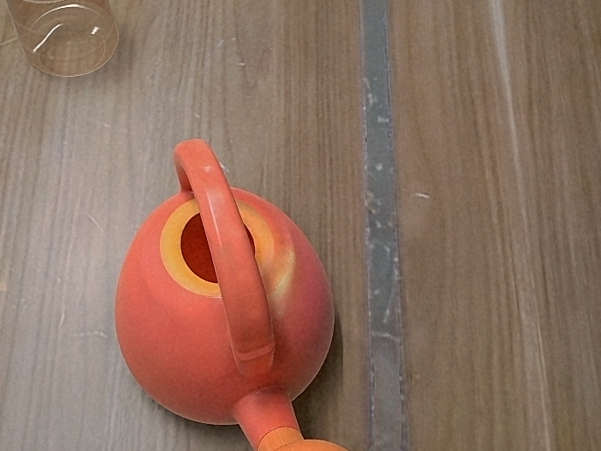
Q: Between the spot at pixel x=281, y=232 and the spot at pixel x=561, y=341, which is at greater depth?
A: spot at pixel x=561, y=341
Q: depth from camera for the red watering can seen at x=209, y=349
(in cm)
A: 33.6
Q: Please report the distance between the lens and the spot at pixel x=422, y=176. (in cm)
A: 48.2
